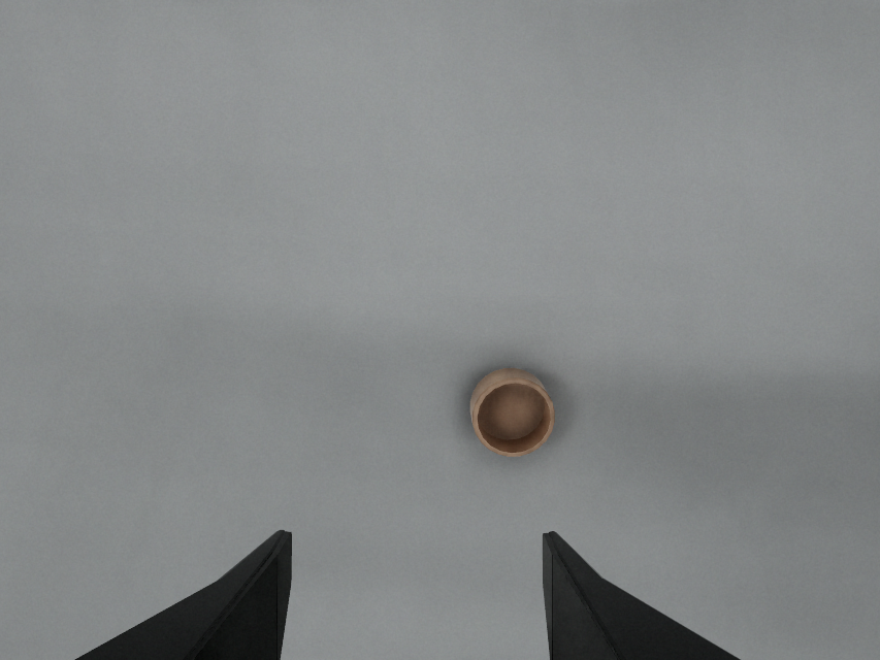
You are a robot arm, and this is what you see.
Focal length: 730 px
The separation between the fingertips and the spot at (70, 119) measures twenty-two centimetres.
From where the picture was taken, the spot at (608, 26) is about twenty-six centimetres away.
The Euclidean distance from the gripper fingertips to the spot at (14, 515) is twenty-three centimetres.
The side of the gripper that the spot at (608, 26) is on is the right.
